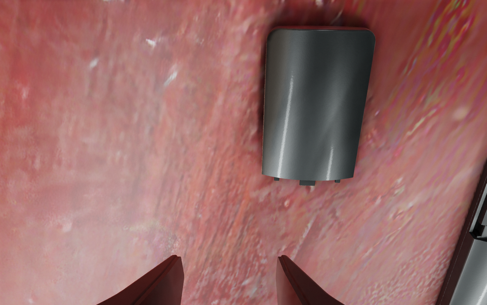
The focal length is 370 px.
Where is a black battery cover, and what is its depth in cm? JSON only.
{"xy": [303, 122], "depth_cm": 13.3}
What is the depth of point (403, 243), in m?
0.166
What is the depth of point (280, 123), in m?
0.135
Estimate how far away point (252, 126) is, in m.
0.144
